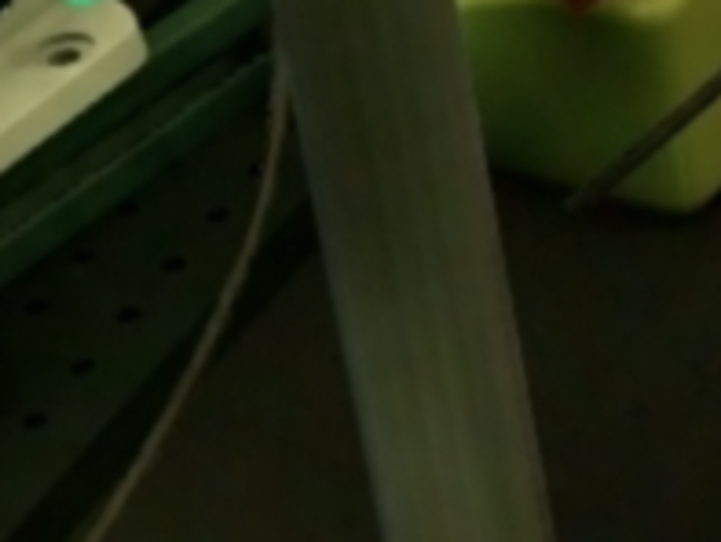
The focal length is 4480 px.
The spot at (155, 104) is at a depth of 1140 mm.
A straight line from the spot at (155, 104) to the spot at (539, 492) would be 310 mm long.
Of the spot at (232, 433) and the spot at (539, 492), the one sitting further away is the spot at (232, 433).
Between the spot at (20, 313) and the spot at (649, 144), the object deeper in the scene is the spot at (20, 313).
The camera depth at the spot at (203, 444) is 1045 mm.
The camera depth at the spot at (309, 353) is 1072 mm.
